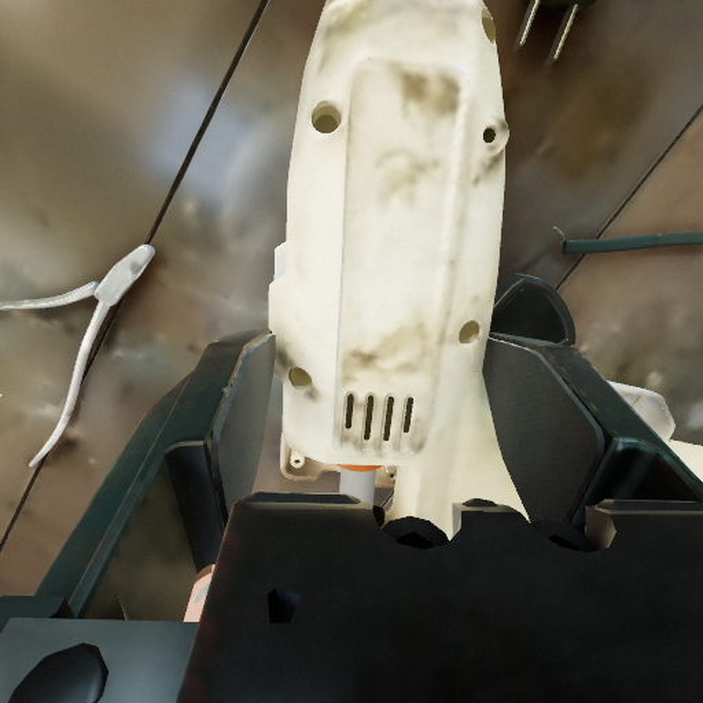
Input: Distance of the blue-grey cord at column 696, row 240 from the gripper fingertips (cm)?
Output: 14.1
